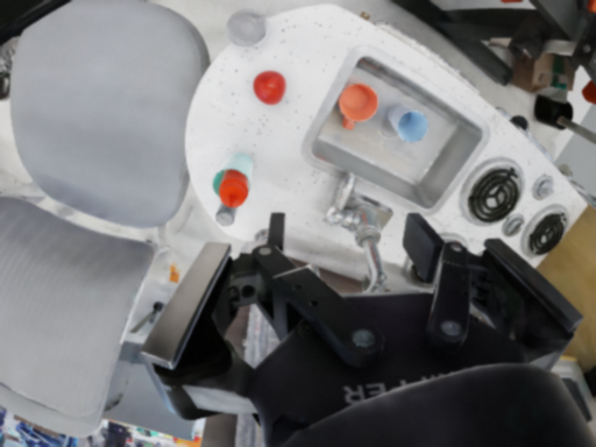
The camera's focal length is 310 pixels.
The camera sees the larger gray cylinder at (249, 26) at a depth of 10.6in.
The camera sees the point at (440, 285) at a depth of 3.6in.
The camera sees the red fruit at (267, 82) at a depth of 12.8in.
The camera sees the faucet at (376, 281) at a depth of 13.3in.
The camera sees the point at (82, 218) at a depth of 45.7in.
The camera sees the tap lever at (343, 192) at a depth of 16.3in.
